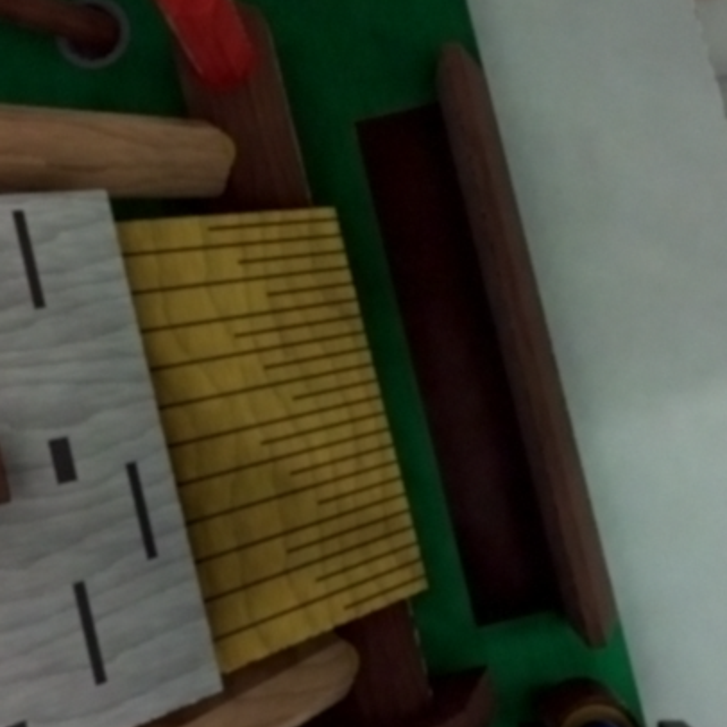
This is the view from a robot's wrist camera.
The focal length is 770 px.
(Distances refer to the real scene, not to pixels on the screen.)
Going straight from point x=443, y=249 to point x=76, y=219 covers 10.5 centimeters.
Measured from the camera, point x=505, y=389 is 21.4 centimeters away.
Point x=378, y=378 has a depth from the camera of 20.7 centimeters.
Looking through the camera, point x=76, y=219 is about 14.5 centimeters away.
